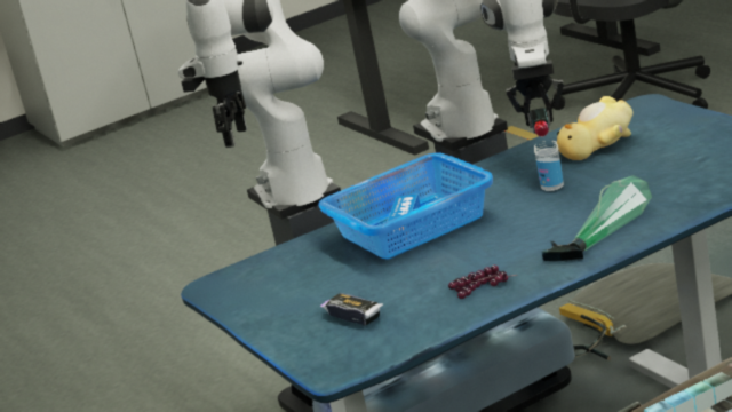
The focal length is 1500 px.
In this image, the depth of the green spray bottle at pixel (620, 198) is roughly 3.26 m.
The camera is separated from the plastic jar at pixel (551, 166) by 3.49 m.
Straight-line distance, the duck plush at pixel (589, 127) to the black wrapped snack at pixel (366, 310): 0.88 m.
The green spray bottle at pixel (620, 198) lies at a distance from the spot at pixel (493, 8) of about 0.53 m.
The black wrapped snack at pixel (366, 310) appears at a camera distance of 3.07 m.
